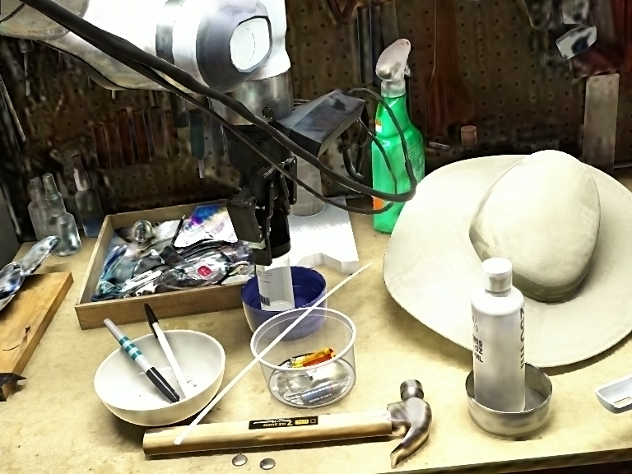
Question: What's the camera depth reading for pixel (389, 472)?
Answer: approx. 78.7 cm

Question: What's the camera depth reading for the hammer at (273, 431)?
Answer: approx. 82.5 cm

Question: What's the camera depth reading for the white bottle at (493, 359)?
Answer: approx. 78.8 cm

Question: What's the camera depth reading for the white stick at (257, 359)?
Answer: approx. 86.2 cm

